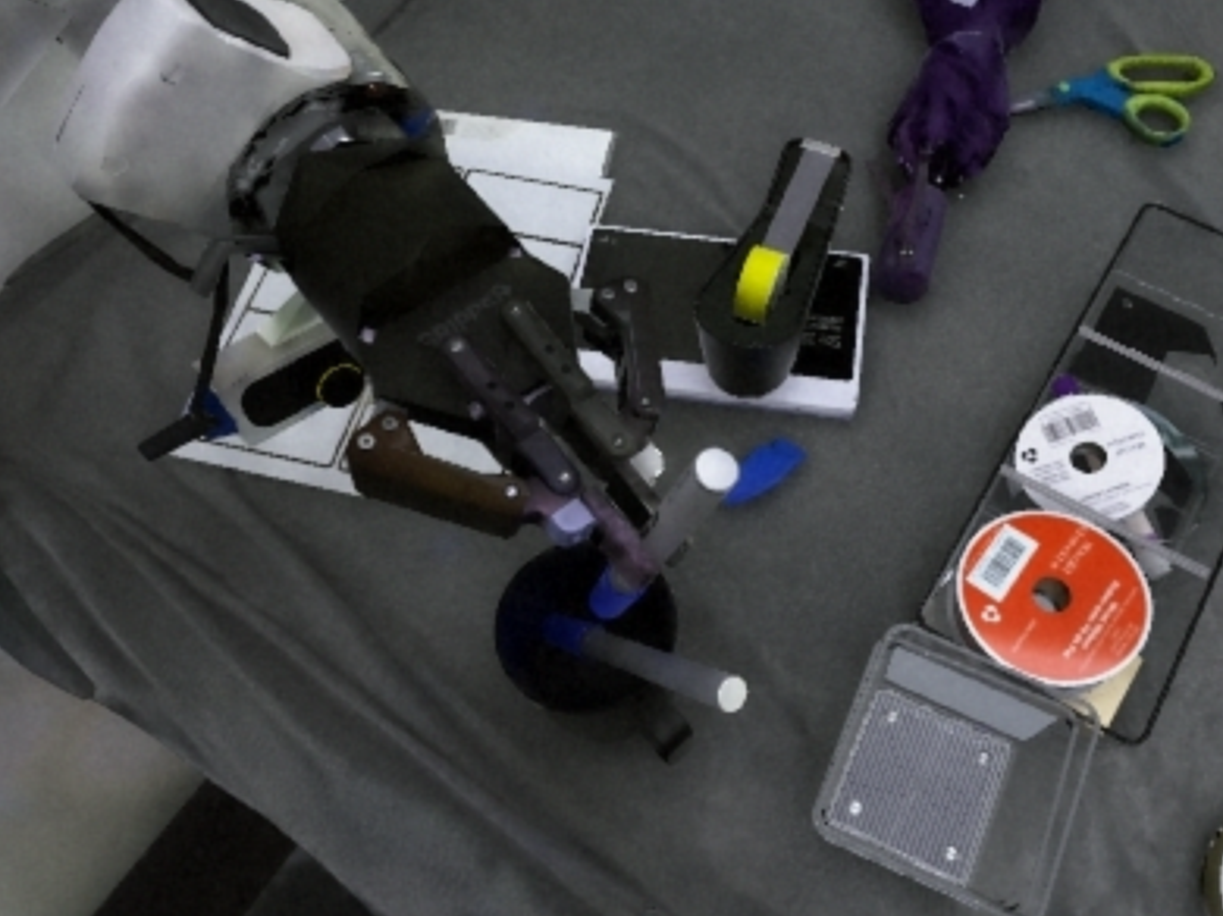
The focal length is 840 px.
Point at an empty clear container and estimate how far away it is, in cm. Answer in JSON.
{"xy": [954, 745], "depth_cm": 43.4}
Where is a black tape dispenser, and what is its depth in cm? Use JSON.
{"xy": [741, 374], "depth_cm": 49.0}
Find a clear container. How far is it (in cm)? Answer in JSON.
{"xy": [1168, 261], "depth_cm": 55.5}
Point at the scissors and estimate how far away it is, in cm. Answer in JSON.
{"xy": [1117, 105], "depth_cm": 62.5}
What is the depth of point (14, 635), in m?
0.49
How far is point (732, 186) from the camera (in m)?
0.61
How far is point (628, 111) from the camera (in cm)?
63.7
